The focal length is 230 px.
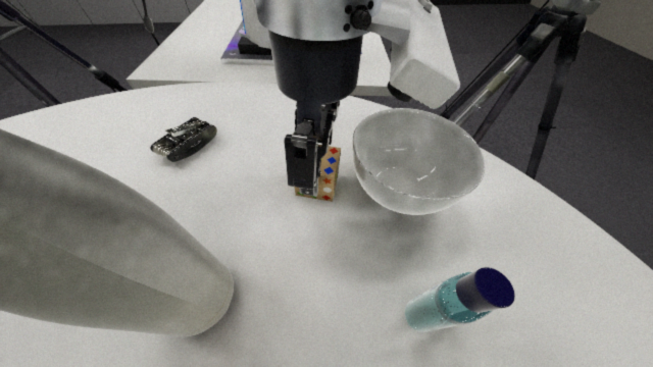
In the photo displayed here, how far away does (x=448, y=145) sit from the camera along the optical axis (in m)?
0.308

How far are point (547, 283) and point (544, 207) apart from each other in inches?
4.64

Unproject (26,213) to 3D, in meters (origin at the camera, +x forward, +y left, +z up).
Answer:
(0.075, 0.100, -0.010)

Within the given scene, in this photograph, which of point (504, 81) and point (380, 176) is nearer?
point (380, 176)

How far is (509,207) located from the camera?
32.0cm

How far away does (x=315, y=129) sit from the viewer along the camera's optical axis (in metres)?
0.202

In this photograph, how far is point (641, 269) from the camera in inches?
10.74

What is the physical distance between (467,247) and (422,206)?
0.345 ft

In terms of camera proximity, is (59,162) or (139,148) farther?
(139,148)

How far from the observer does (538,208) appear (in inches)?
12.62

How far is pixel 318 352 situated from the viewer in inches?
8.40

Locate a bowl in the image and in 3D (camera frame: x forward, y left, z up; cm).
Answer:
(397, 146), at (34.7, -10.9, 5.7)

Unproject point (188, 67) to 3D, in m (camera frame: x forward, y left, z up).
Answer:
(0.521, 0.319, 0.268)

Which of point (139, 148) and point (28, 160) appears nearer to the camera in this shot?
point (28, 160)

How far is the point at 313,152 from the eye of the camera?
7.34 inches

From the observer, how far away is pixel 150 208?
124 mm

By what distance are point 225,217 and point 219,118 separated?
0.693 feet

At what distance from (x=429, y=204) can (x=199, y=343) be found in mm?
261

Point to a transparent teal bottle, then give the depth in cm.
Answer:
(424, 314), 19.0 cm

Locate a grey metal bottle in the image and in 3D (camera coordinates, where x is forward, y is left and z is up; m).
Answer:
(127, 245), at (0.105, 0.092, -0.029)
